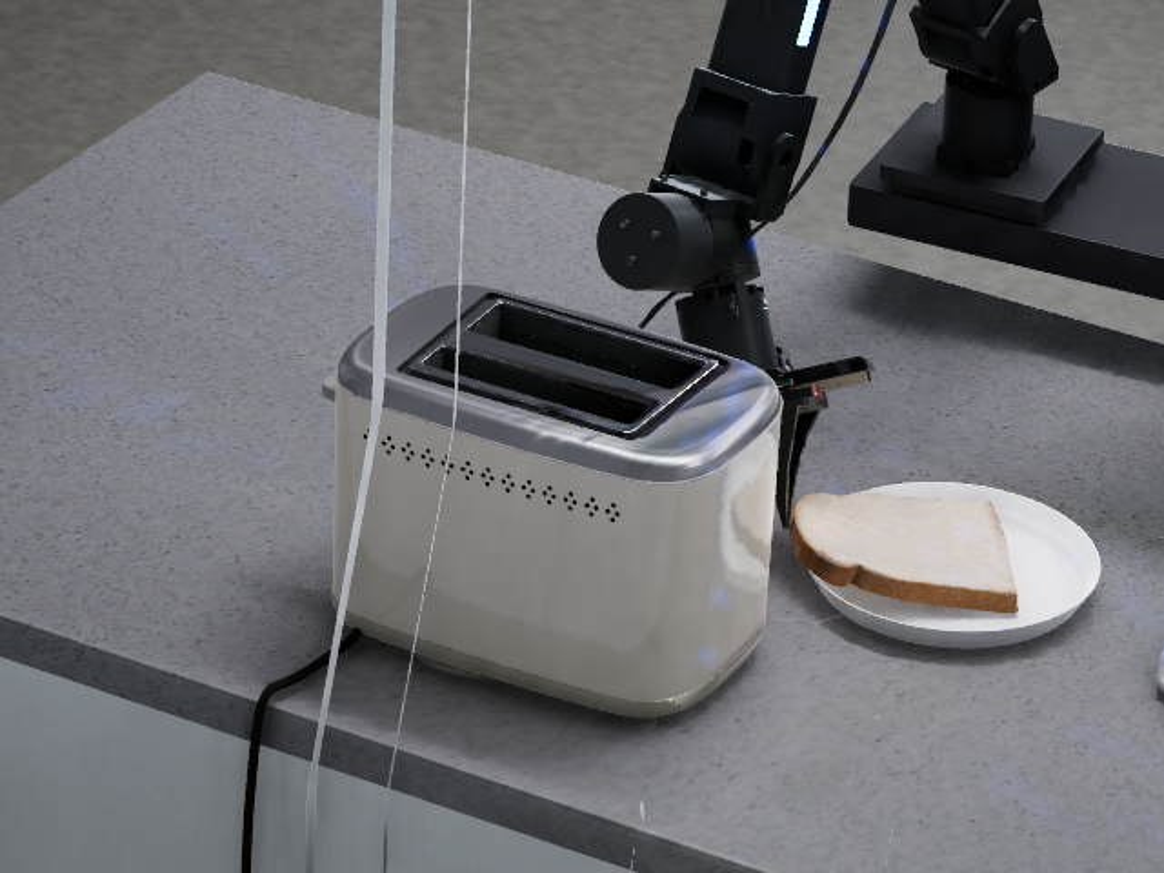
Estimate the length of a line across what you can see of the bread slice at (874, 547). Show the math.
Physical size ≈ 14.0 cm
Endpoints: (789, 541), (1009, 558)
Size in pixels = √((1009 - 789)² + (558 - 541)²) = 221 px
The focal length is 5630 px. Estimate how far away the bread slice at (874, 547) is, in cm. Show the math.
Distance from the camera = focal length × physical size / size in pixels = 5630 × 14.0 / 221 = 356.7 cm
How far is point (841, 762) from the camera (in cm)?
335.1
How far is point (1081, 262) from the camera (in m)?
3.790
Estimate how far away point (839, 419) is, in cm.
372.9
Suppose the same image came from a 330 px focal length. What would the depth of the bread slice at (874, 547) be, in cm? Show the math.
Distance from the camera = focal length × physical size / size in pixels = 330 × 14.0 / 221 = 20.9 cm
